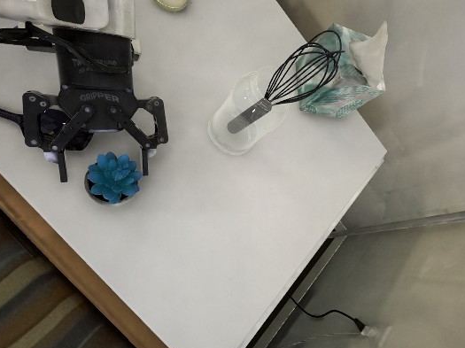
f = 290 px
Query: Estimate how far from the lens the black whisk at 322,53 is.
Result: about 286 millimeters
Query: Estimate how far from the lens the blue succulent at 118,183 is.
Result: about 362 millimeters
Query: How wide must the gripper open to fit around the blue succulent at 118,183?
Result: about 63 millimeters
Query: Can you estimate how far the blue succulent at 118,183 is from the black whisk at 322,53?
Result: about 284 millimeters
